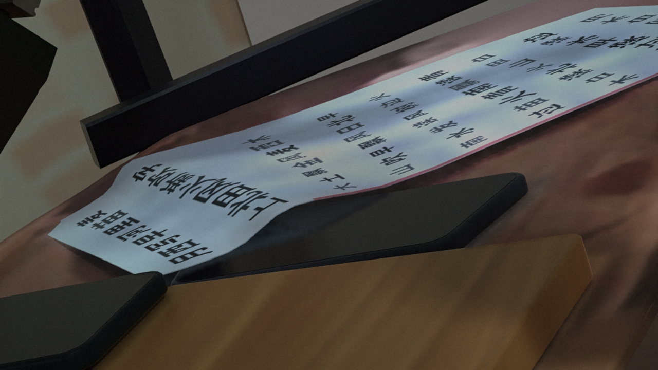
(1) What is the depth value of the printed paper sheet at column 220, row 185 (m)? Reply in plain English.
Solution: The printed paper sheet at column 220, row 185 sits about 1.138 meters away.
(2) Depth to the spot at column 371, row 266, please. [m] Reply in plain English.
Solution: Close to 0.956 meters.
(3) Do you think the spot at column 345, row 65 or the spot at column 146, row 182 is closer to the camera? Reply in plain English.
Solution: The spot at column 146, row 182.
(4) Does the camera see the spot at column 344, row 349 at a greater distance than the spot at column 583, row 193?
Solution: nope
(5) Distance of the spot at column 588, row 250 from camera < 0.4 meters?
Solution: nope
